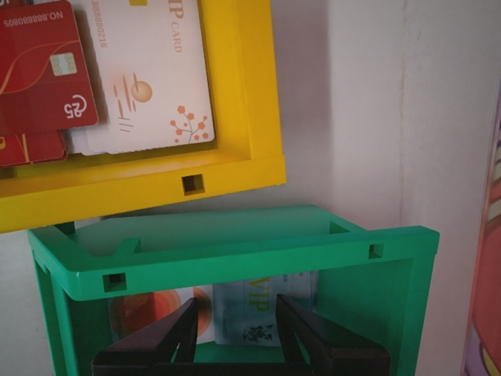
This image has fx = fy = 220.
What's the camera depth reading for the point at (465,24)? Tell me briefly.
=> 16.9 cm from the camera.
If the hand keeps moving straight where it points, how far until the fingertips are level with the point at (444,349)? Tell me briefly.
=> Looks like 6.8 cm.
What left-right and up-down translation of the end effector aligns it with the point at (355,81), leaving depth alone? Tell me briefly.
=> Approximately 8.4 cm right and 15.4 cm up.
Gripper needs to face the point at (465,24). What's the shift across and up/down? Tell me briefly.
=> Translate 17.1 cm right and 20.0 cm up.
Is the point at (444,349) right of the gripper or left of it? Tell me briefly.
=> Should be right.
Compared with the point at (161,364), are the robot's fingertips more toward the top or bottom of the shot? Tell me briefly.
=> The robot's fingertips are closer to the top edge than the point at (161,364).
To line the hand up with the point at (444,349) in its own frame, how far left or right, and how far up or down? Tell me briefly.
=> Go 21.5 cm right and 9.5 cm down.
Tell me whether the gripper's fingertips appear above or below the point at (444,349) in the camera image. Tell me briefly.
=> The gripper's fingertips appear above the point at (444,349) in the camera image.
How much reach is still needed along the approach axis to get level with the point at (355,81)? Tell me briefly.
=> 2.0 cm along the approach axis.
